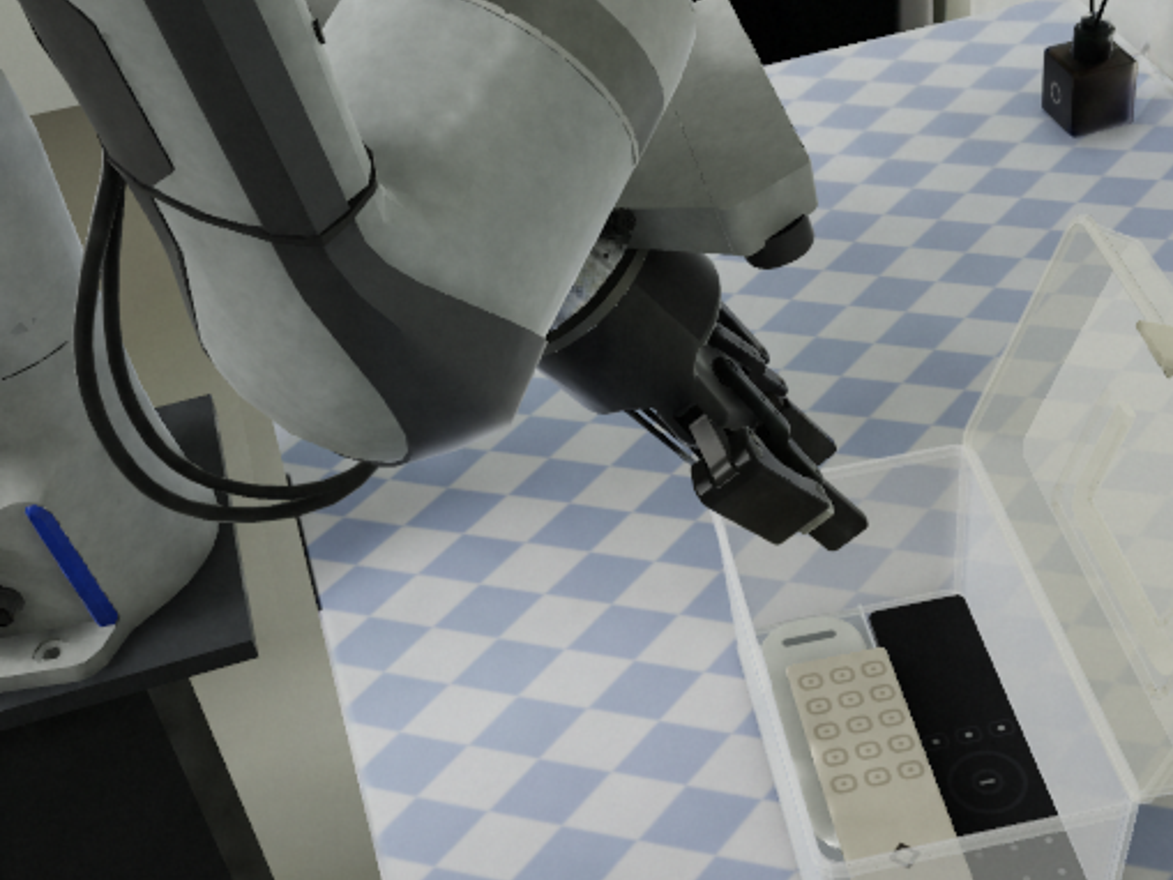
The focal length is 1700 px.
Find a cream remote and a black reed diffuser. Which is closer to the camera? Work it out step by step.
Cream remote: pixel (879, 795), depth: about 66.3 cm
Black reed diffuser: pixel (1079, 93), depth: about 105.9 cm
Depths: 66.3 < 105.9
Closer to the camera: cream remote
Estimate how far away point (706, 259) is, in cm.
64.1
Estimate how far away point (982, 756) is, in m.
0.70
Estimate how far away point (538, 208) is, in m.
0.46
